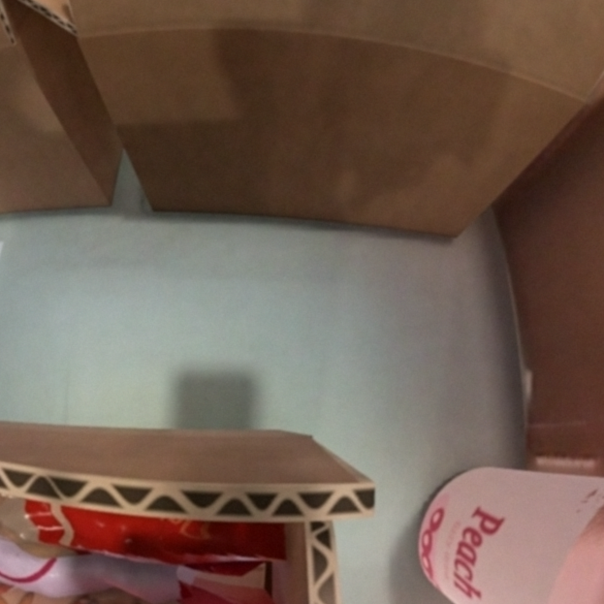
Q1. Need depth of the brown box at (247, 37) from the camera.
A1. 130 mm.

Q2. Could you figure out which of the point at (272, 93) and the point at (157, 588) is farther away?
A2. The point at (272, 93).

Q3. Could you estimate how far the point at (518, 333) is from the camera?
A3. 261 mm.

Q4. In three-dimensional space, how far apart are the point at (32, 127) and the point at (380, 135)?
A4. 166 mm.

